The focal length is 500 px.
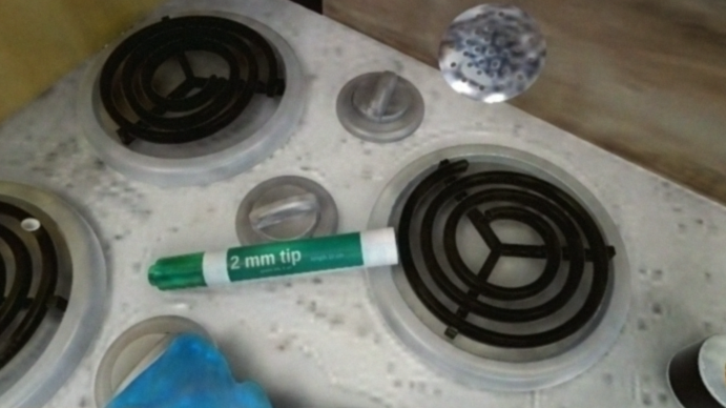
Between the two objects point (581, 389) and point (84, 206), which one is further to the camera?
point (84, 206)

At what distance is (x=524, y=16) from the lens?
223 millimetres

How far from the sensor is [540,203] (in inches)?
10.06

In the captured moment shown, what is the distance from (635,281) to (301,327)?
17.0 cm

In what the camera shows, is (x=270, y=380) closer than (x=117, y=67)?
Yes

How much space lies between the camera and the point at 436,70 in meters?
0.325

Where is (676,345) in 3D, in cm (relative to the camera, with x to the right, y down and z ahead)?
(14.9, 6.7, 24.0)

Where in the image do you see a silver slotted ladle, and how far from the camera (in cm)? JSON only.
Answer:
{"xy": [506, 78], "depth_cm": 24.7}

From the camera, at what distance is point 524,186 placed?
26.5cm

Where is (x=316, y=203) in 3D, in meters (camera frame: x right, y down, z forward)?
(-0.024, 0.000, 0.255)

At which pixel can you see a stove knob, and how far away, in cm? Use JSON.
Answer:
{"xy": [285, 221], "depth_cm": 25.3}

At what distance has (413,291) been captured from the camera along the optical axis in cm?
23.4

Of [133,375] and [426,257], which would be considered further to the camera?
[426,257]

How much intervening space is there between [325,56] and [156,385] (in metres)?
0.221

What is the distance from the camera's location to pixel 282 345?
0.764 ft

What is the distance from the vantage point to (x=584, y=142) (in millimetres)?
300

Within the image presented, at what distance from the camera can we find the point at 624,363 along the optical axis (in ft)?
0.770

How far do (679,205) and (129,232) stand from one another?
0.981ft

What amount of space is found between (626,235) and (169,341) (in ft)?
0.772
